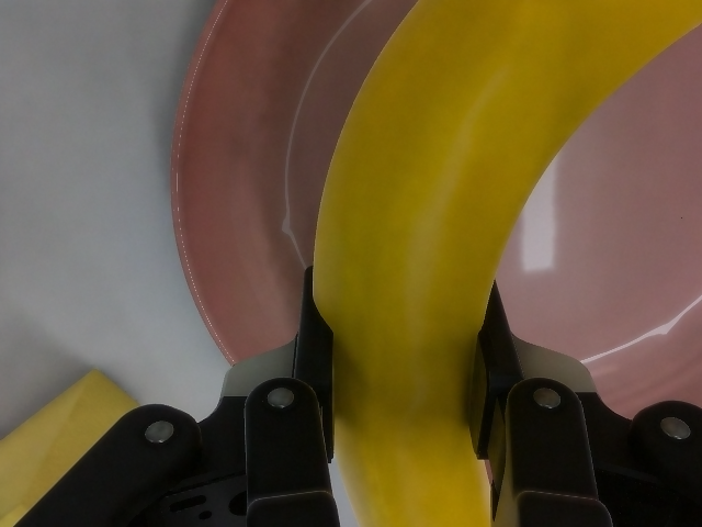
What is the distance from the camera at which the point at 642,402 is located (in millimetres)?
225

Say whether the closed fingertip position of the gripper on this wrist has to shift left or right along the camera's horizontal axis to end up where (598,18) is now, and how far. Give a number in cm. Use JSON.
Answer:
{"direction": "right", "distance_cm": 2.6}

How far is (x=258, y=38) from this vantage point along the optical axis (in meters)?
0.17

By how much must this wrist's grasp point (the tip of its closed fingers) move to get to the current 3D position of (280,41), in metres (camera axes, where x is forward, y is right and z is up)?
(0.020, -0.028, 0.064)

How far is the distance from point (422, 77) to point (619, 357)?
15.8 centimetres

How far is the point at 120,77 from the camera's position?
0.617ft

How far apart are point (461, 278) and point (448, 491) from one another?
0.05 m

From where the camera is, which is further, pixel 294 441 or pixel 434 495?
pixel 434 495

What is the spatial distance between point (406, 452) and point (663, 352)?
13.1 centimetres

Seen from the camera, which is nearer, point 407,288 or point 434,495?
point 407,288

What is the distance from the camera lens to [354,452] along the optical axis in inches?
5.36

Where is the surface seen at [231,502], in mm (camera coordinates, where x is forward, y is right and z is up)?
(108, -19, -38)

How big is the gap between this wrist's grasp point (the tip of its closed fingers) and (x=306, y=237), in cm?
6.1

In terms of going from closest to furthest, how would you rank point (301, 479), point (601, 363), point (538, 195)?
point (301, 479) < point (538, 195) < point (601, 363)

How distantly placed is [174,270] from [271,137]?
5.8 cm

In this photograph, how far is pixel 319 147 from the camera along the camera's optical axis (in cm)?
19.3

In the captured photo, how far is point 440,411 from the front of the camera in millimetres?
128

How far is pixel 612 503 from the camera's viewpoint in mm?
106

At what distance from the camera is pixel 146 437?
10.2 centimetres

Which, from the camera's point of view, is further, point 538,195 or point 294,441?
point 538,195

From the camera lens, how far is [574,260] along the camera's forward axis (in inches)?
8.23

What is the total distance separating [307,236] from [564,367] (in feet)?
0.34

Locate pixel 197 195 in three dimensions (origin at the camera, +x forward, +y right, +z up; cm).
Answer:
(17.9, -4.1, 1.8)

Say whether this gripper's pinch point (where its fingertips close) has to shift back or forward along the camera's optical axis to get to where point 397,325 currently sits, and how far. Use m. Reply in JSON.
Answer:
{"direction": "back", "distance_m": 0.036}

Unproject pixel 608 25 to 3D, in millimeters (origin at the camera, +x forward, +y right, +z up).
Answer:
(98, 37, 34)

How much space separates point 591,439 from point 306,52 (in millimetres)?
121

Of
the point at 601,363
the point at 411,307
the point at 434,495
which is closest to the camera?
the point at 411,307
